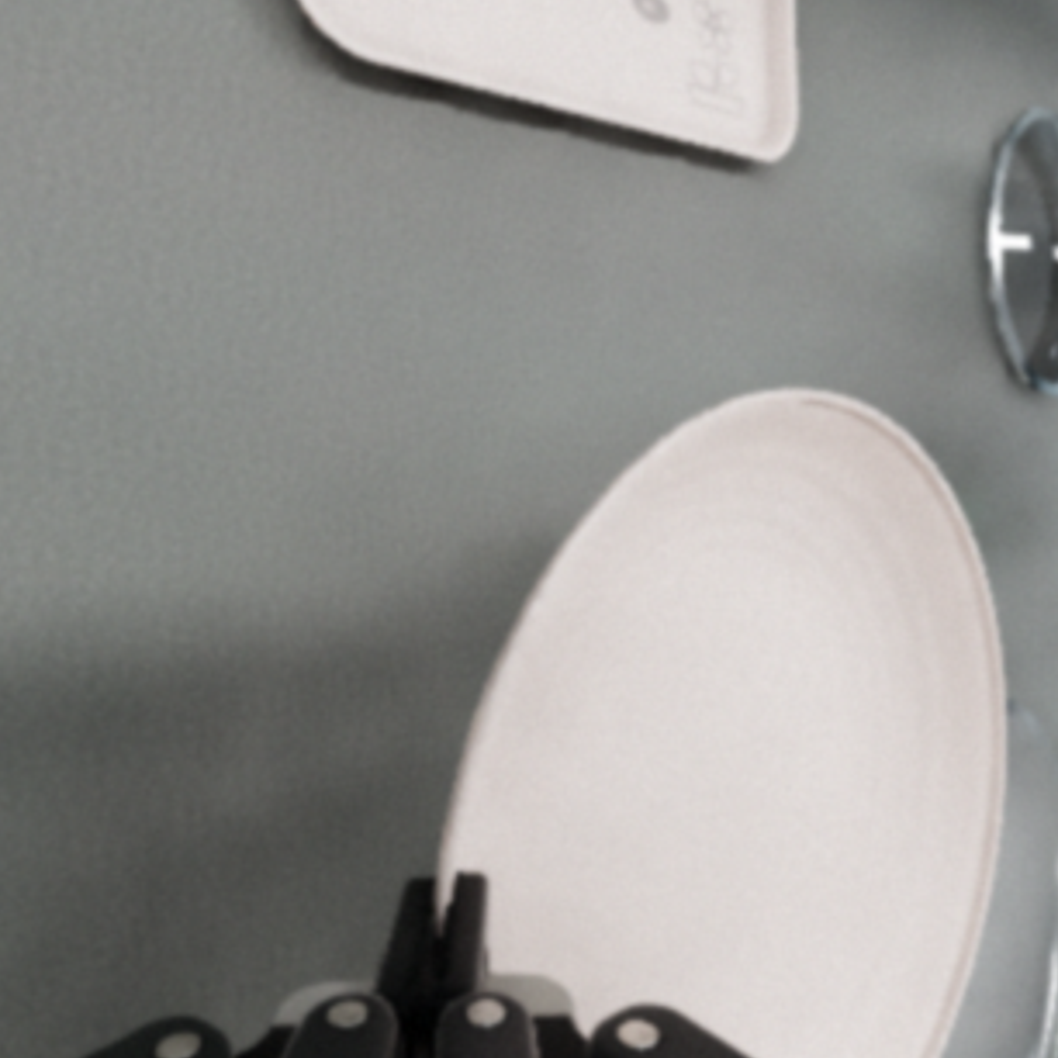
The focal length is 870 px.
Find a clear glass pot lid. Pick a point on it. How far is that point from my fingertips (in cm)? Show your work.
Where the fingertips would meet: pixel (446, 933), depth ≈ 15.2 cm
Clear glass pot lid: pixel (1056, 212), depth ≈ 70.7 cm
Forward = object depth - fingertip depth = 70.7 - 15.2 = 55.5 cm
Right of the fingertips ≈ 42.3 cm
Down from the fingertips ≈ -29.0 cm
Straight-line distance = √(forward² + right² + down²) = √(55.5² + 42.3² + (-29.0)²) = 75.6 cm
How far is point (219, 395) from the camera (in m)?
0.312
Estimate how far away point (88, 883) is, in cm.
28.7
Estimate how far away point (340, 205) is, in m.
0.341
